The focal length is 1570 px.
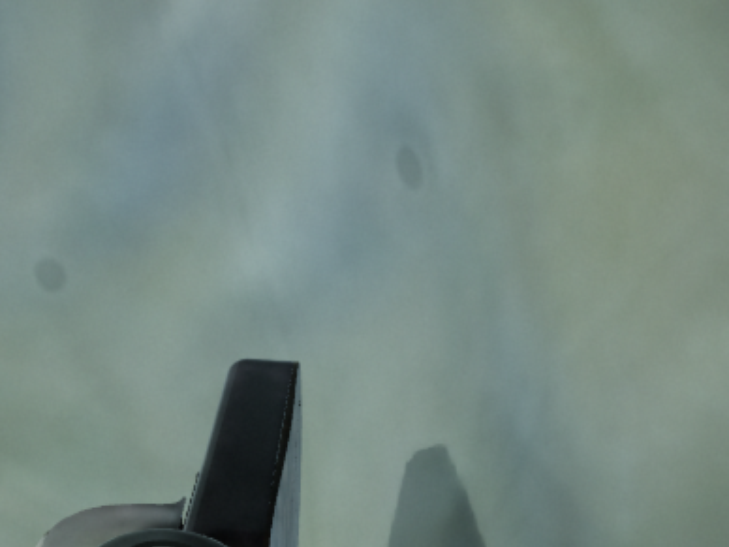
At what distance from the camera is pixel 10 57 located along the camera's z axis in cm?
20.6

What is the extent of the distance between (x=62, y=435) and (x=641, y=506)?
0.346 feet

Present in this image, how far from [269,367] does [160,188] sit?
0.199 feet

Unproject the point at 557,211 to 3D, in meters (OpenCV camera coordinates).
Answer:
(0.017, -0.006, 0.143)

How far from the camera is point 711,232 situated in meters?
0.135

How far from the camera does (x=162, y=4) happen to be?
189 mm

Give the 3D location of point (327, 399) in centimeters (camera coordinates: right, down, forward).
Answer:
(-0.5, 1.6, 19.5)

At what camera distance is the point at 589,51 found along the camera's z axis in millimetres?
140

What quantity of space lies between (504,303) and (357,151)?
0.100 feet

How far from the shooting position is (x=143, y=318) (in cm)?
21.3

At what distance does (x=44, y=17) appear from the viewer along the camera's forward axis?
200 mm

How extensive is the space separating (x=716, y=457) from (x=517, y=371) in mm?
24

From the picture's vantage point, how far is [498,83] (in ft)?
0.482

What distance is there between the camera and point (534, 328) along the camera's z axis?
0.146 m

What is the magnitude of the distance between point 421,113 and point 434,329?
2.6 centimetres

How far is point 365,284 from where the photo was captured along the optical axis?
0.608ft

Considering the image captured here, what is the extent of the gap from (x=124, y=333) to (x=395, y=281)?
5.1cm

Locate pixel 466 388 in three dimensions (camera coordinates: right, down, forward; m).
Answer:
(0.011, 0.012, 0.170)
